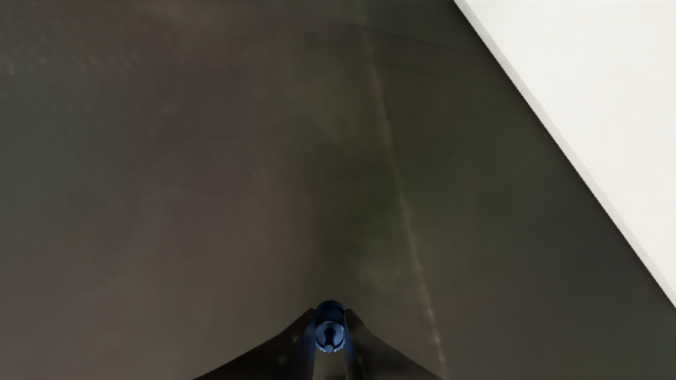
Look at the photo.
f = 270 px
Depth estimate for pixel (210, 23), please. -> 133mm.
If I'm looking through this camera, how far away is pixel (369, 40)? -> 133mm.
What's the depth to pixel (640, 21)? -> 126mm.
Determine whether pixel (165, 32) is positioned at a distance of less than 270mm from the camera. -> Yep.
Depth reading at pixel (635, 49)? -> 127mm.
